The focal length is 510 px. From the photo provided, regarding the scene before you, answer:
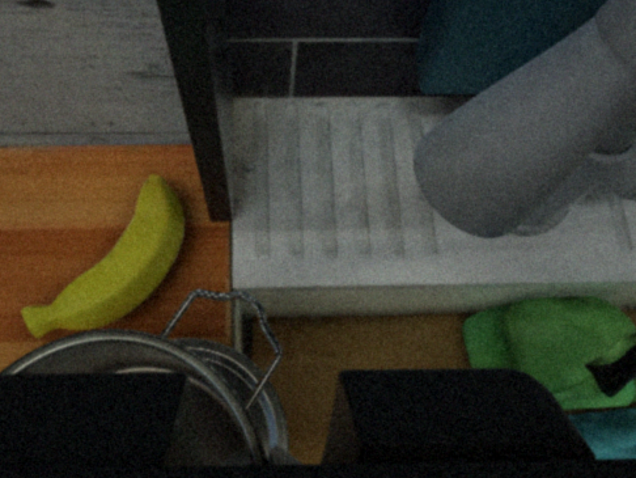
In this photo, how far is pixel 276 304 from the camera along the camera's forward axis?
325 millimetres

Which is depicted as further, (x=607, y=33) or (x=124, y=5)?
(x=124, y=5)

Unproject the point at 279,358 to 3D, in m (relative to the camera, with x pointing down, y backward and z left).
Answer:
(0.035, -0.149, 0.011)

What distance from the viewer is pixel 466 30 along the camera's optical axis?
21.1cm

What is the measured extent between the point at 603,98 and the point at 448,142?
0.037 m

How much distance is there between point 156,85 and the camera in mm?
240

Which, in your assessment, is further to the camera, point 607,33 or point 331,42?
point 331,42

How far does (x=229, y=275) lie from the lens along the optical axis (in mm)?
269

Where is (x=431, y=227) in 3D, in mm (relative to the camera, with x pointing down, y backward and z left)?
(-6, -291, -63)

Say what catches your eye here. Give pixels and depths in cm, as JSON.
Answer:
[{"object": "gray faucet spout", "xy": [585, 77], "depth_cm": 11.2}, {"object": "yellow banana", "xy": [160, 228], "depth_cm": 24.5}]

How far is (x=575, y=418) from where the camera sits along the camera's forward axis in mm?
344

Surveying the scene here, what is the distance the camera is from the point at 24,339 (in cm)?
24.8

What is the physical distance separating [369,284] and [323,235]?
37 millimetres

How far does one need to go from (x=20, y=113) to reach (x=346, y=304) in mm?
217

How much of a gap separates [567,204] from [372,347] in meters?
0.162

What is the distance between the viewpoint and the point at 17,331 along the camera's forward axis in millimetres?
249

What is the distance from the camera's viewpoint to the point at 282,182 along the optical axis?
0.289m

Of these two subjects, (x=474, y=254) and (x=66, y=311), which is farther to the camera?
(x=474, y=254)
